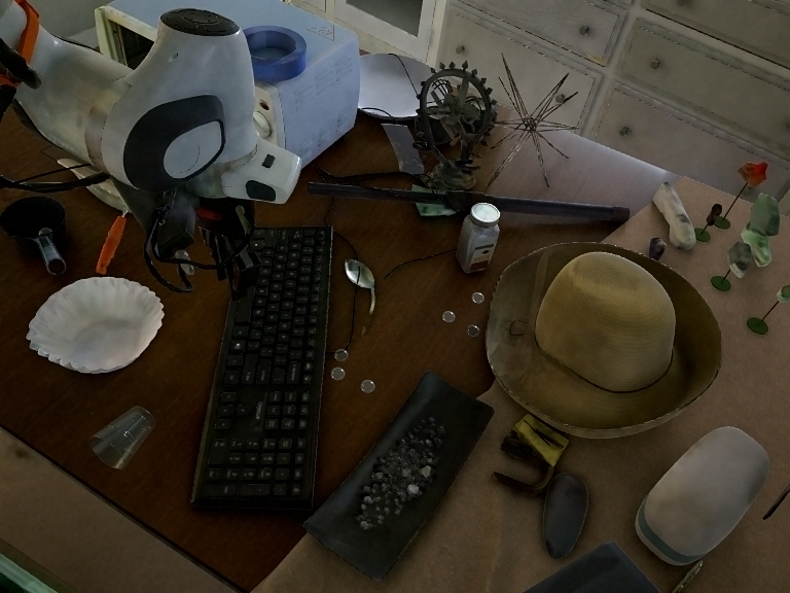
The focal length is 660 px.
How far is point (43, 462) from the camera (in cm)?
153.9
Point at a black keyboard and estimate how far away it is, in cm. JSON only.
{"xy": [235, 467], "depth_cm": 76.6}
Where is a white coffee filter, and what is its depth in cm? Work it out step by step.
Position in the image: (96, 325)
Opposite edges: (53, 294), (141, 353)
Apparent size = √((141 − 53)² + (353 − 294)²) = 106 px
Physical size ≈ 13.8 cm
Depth = focal length × physical size / apparent size = 660 × 13.8 / 106 = 85.9 cm
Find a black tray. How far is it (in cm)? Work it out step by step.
Position in the image: (390, 507)
Opposite edges: (339, 556), (466, 393)
Apparent size = √((466 − 339)² + (556 − 393)²) = 207 px
Physical size ≈ 25.3 cm
Depth = focal length × physical size / apparent size = 660 × 25.3 / 207 = 80.7 cm
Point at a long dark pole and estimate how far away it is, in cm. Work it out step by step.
Position in the image: (506, 205)
Opposite edges: (445, 202), (628, 218)
Apparent size = √((628 − 445)² + (218 − 202)²) = 184 px
Physical size ≈ 32.2 cm
Depth = focal length × physical size / apparent size = 660 × 32.2 / 184 = 115.5 cm
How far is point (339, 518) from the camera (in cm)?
73.1
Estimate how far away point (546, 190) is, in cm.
117.7
